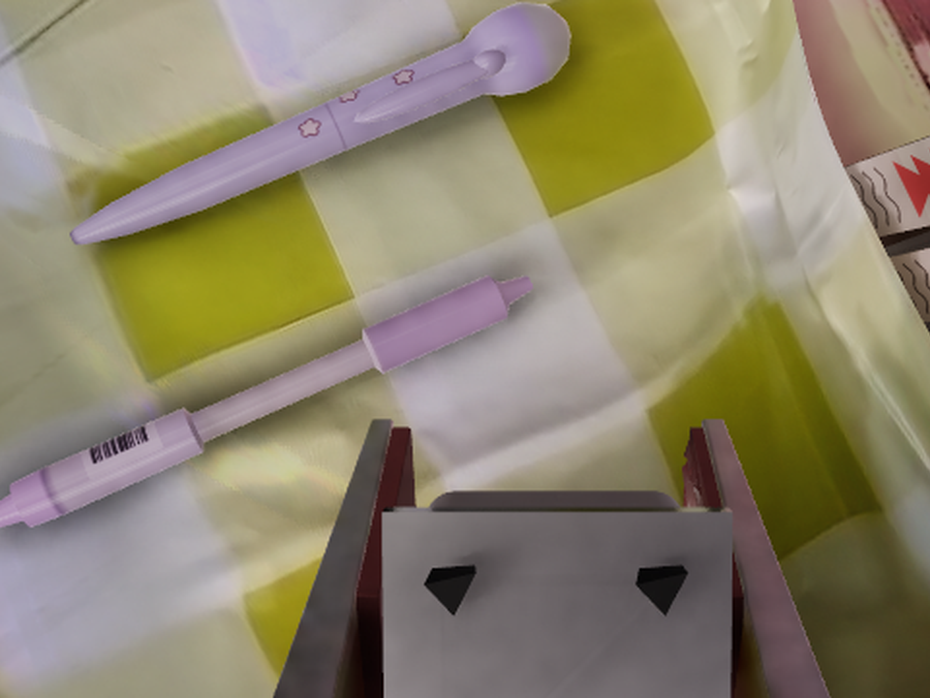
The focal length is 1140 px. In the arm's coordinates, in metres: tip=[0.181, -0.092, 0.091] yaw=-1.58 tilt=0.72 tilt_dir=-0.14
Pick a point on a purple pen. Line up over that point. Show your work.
Purple pen: pixel (520, 61)
Spot straight below the gripper: (506, 520)
Error right in the image ≈ 0.002 m
Error up in the image ≈ 0.111 m
Image right, in the arm's axes = (cos(yaw), sin(yaw)) = (cos(-1.58), sin(-1.58)) = (-0.009, -1.000)
Image up, in the arm's axes = (-sin(yaw), cos(yaw)) = (1.000, -0.009)
Move = error right * image right + error up * image up = 0.002 * (-0.009, -1.000) + 0.111 * (1.000, -0.009) = (0.111, -0.003) m
Goal = tip + move = (0.181, -0.092) + (0.111, -0.003) = (0.292, -0.095) m
Length of the move = sqrt(0.111^2 + (-0.003)^2) = 0.111 m
Lined up already (within 0.02 m)? 0.111 >= 0.02, so no
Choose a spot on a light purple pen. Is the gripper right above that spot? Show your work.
Light purple pen: pixel (419, 340)
Spot straight below the gripper: (506, 520)
Error right in the image ≈ -0.021 m
Error up in the image ≈ 0.042 m
Image right, in the arm's axes = (cos(yaw), sin(yaw)) = (cos(-1.58), sin(-1.58)) = (-0.009, -1.000)
Image up, in the arm's axes = (-sin(yaw), cos(yaw)) = (1.000, -0.009)
Move = error right * image right + error up * image up = -0.021 * (-0.009, -1.000) + 0.042 * (1.000, -0.009) = (0.042, 0.021) m
Goal = tip + move = (0.181, -0.092) + (0.042, 0.021) = (0.223, -0.071) m
Length of the move = sqrt(0.042^2 + 0.021^2) = 0.047 m
Lined up (within 0.02 m)? 0.047 >= 0.02, so no
